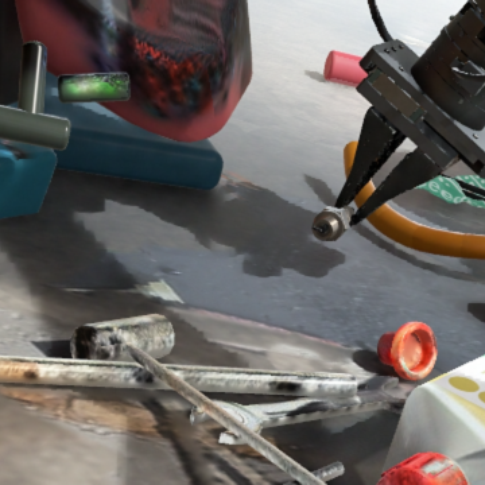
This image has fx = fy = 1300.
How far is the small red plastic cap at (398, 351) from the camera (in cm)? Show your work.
Physical size: about 3.3 cm
Edges: (377, 351), (436, 351)
Apparent size = 436 - 377 = 59 px
Distance from the camera = focal length * physical size / apparent size = 1300 * 3.3 / 59 = 72.7 cm
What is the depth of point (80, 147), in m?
0.867
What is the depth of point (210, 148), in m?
0.916
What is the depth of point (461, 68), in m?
0.747
